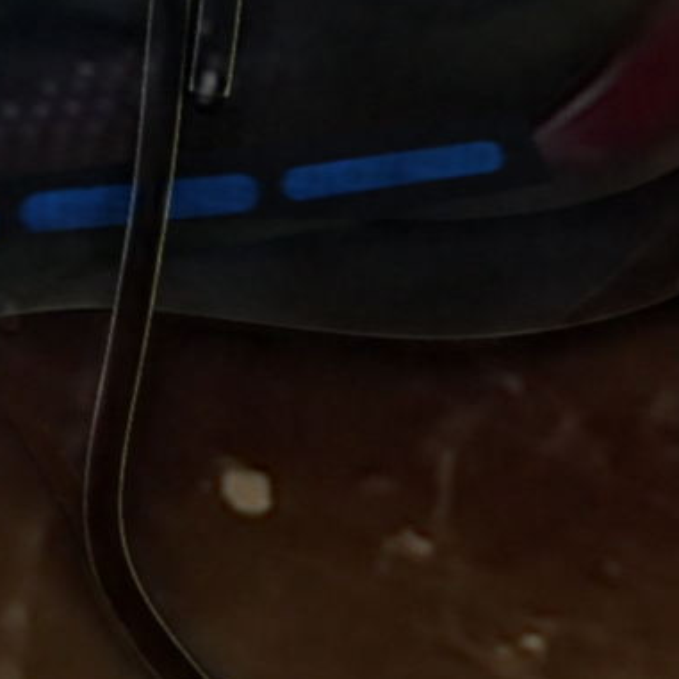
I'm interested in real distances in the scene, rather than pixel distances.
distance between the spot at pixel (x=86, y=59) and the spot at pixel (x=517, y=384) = 92 mm
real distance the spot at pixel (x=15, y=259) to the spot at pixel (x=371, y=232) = 52 mm
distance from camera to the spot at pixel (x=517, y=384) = 591 mm
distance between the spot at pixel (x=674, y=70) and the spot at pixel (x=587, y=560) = 73 mm
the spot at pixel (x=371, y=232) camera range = 561 mm
